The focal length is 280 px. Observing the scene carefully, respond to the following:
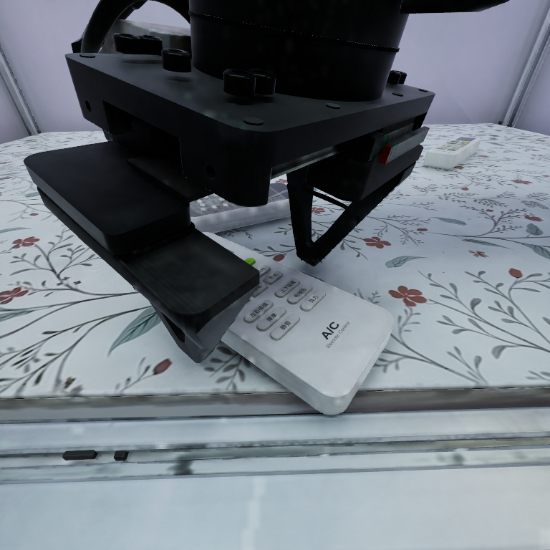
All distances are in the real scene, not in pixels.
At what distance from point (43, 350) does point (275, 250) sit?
14.4 cm

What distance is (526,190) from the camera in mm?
302

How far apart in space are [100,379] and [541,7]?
1011 millimetres

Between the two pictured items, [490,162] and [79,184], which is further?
[490,162]

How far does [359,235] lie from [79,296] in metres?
0.198

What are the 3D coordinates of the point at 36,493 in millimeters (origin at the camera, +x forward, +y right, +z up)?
(87, -75, -69)

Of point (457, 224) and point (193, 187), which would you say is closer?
point (193, 187)

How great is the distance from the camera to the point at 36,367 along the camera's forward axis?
0.412ft

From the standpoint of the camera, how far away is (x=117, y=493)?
87mm

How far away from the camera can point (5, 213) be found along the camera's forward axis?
27.0 centimetres

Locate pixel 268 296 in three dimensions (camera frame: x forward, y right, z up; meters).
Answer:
(0.137, -0.003, -0.011)

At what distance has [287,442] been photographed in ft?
0.324

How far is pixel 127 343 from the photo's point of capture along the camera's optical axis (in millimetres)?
136

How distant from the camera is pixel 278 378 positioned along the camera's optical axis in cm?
11.1

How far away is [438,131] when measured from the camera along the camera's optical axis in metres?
0.606

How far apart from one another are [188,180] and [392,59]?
0.062 m

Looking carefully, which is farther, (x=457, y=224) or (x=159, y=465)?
(x=457, y=224)
